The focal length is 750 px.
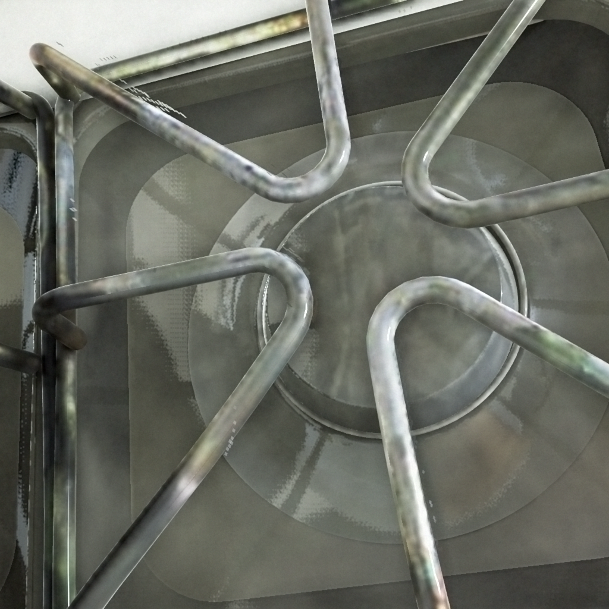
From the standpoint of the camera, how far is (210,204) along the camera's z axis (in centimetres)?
28.5

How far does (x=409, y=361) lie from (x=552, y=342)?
50 millimetres

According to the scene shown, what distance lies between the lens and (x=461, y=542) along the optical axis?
0.224 m

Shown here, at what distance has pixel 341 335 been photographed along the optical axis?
22.5 centimetres

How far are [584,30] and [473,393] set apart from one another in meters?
0.138

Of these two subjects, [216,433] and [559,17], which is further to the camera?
[559,17]

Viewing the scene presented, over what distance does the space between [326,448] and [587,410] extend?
81 mm

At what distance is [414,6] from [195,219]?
0.366ft

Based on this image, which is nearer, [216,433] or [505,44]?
[216,433]

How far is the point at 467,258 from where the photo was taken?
225mm

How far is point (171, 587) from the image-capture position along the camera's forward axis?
239 millimetres

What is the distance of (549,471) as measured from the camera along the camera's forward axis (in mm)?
224

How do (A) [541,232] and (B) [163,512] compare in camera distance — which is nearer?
(B) [163,512]

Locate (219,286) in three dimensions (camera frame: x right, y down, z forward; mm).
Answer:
(-31, -6, 270)

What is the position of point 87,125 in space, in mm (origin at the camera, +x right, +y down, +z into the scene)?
(-84, -70, 289)

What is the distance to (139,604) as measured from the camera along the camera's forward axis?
0.773ft

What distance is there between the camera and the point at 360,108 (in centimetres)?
28.3
